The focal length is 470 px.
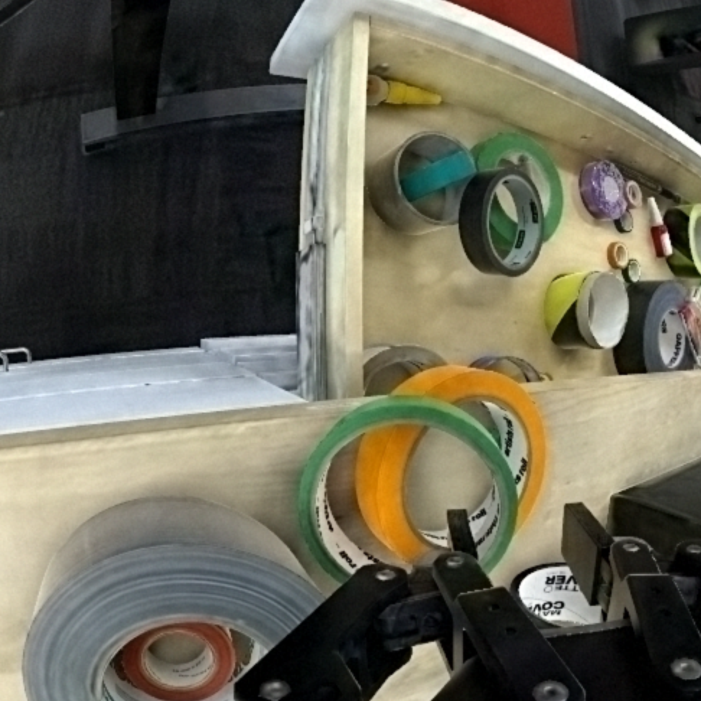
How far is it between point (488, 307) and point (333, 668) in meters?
0.40

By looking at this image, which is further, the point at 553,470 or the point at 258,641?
the point at 553,470

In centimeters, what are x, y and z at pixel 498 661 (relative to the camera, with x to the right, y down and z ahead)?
(2.4, 5.3, 6.4)

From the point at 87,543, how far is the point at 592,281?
1.481ft

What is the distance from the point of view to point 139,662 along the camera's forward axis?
0.523 feet

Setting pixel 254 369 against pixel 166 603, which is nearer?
pixel 166 603

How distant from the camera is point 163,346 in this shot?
0.99m

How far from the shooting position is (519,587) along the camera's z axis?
25.5 centimetres

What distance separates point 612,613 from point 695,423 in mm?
379

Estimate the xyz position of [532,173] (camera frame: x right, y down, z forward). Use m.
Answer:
(0.181, -0.188, 0.438)

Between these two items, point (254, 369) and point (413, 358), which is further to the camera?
point (254, 369)

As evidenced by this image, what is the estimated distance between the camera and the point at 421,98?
14.88 inches

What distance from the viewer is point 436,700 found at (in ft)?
0.22

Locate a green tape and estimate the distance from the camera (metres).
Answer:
(416, 410), 0.175 metres

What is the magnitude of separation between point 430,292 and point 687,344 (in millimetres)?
401

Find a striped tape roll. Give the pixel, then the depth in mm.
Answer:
(584,290), 418 mm

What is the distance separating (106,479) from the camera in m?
0.17

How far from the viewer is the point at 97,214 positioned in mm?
914

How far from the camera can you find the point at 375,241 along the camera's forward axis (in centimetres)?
38.7
